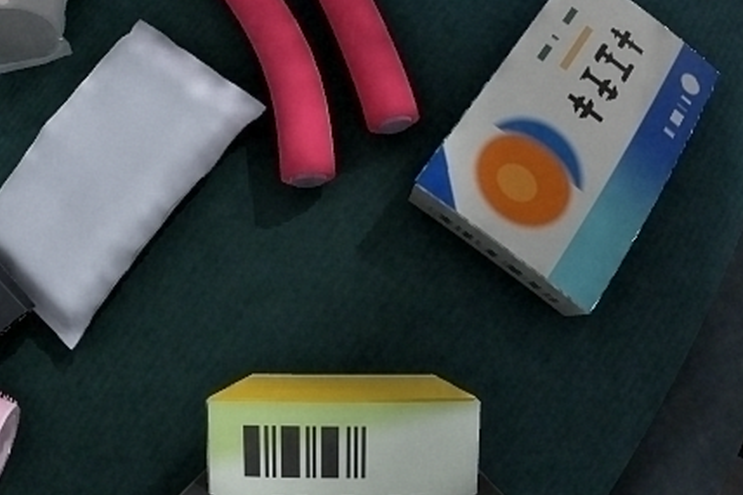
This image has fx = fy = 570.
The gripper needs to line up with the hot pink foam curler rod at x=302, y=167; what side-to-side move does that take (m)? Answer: left by 0.010
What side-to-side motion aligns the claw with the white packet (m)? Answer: left by 0.073
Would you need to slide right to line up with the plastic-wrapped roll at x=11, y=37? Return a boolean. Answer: False
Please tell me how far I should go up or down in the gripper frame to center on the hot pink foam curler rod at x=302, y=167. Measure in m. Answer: up by 0.044
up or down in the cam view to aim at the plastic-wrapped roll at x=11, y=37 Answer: up
